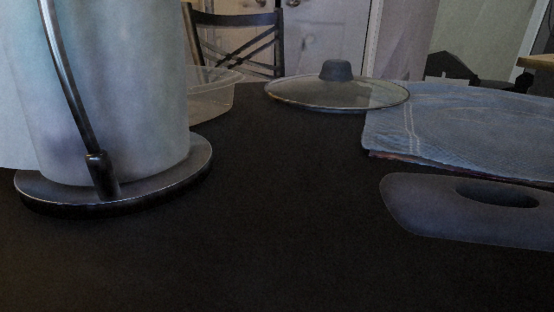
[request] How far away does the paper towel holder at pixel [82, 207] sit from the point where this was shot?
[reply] 23.2 cm
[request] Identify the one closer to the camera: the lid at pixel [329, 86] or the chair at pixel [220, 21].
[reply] the lid
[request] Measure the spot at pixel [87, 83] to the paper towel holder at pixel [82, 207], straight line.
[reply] 9.1 cm
